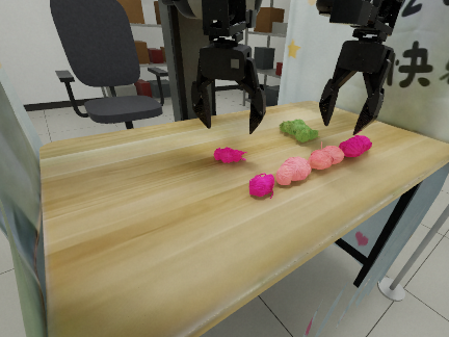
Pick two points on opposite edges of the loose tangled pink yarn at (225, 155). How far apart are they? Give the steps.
True size: about 7.4 cm
Edge pixels: (214, 152), (245, 160)
Apparent size = sqrt((245 - 214)^2 + (160 - 152)^2) = 32 px
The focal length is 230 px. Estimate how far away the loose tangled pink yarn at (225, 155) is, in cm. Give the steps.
Distance = focal length * true size / apparent size = 230 * 7.4 / 32 = 53.2 cm
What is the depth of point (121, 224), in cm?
35.4
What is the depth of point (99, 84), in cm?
170.8
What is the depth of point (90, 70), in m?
1.650
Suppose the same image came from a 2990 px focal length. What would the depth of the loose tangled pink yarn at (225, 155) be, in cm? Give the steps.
Distance = focal length * true size / apparent size = 2990 * 7.4 / 32 = 691.4 cm
